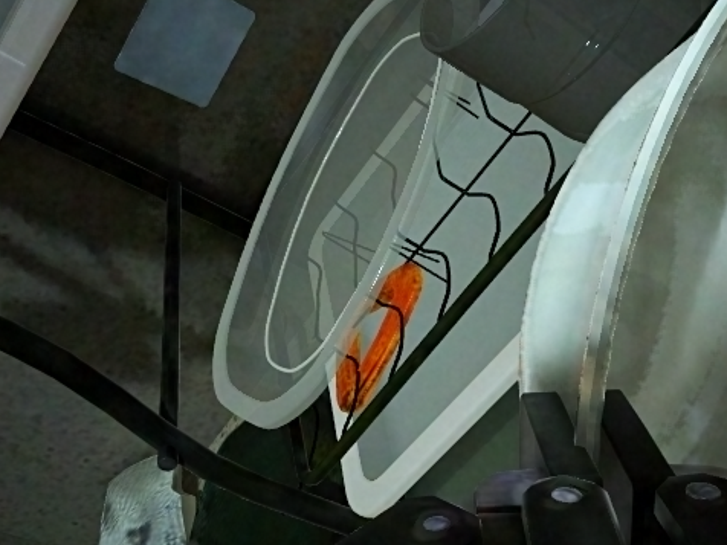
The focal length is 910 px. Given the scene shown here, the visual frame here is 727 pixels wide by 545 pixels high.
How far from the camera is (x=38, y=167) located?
57.5 cm

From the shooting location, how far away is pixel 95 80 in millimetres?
549

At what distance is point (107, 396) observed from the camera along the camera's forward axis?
391mm

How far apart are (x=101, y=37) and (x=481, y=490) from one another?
1.536 feet

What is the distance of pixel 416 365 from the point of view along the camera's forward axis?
0.379m

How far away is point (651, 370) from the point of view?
0.775 ft

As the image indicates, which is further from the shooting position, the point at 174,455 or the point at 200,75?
the point at 200,75

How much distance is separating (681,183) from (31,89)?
43.0 cm

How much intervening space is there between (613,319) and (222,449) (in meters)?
0.542

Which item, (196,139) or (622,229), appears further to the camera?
(196,139)

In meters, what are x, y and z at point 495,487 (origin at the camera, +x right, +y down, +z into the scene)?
(0.020, 0.032, 0.135)

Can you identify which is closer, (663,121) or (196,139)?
(663,121)

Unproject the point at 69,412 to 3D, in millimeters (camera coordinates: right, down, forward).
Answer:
(-224, 107, 693)

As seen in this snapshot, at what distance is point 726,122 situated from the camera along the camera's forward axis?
0.236 metres

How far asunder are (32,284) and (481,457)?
13.63 inches

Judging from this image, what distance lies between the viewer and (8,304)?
0.629m

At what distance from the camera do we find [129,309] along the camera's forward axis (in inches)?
25.52
